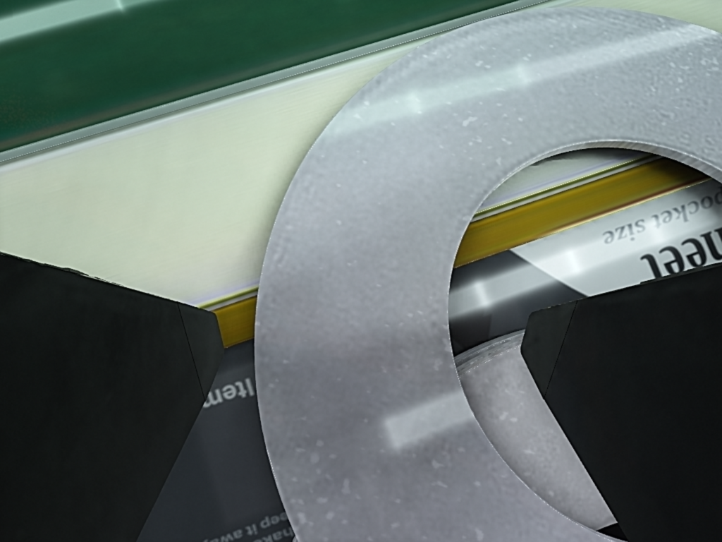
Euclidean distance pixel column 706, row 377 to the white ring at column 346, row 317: 2.7 in
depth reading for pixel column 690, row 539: 1.9 in
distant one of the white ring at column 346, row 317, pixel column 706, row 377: The white ring at column 346, row 317
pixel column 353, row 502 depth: 3.5 in
